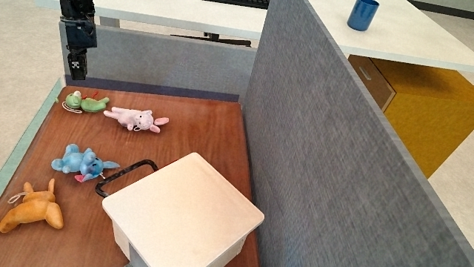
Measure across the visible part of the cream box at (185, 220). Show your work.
Real size ≈ 17.9 cm
Edges: (123, 253), (240, 192)
Apparent size = √((240 - 123)² + (253 - 192)²) = 132 px
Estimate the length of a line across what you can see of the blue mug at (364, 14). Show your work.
Real size ≈ 7.9 cm
Edges: (352, 9), (373, 19)
Apparent size = √((373 - 352)² + (19 - 9)²) = 23 px
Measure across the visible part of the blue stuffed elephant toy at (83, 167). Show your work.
Real size ≈ 4.9 cm
Edges: (77, 180), (91, 152)
Apparent size = √((91 - 77)² + (180 - 152)²) = 31 px
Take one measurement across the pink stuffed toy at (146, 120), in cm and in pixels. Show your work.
Real size ≈ 10.4 cm
Edges: (111, 117), (166, 122)
Apparent size = √((166 - 111)² + (122 - 117)²) = 55 px
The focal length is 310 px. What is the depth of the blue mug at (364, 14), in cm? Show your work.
Depth = focal length × real size / apparent size = 310 × 7.9 / 23 = 106.5 cm
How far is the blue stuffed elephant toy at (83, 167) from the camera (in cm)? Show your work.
Depth = focal length × real size / apparent size = 310 × 4.9 / 31 = 49.0 cm
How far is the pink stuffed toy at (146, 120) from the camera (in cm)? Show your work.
Depth = focal length × real size / apparent size = 310 × 10.4 / 55 = 58.6 cm
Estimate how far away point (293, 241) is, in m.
0.392
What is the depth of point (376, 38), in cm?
109.8
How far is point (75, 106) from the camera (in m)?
0.624
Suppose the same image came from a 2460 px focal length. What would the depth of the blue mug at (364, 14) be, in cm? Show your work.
Depth = focal length × real size / apparent size = 2460 × 7.9 / 23 = 845.0 cm
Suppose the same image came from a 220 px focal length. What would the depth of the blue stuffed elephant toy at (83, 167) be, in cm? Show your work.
Depth = focal length × real size / apparent size = 220 × 4.9 / 31 = 34.8 cm
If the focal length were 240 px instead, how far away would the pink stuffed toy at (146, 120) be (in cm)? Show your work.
Depth = focal length × real size / apparent size = 240 × 10.4 / 55 = 45.4 cm
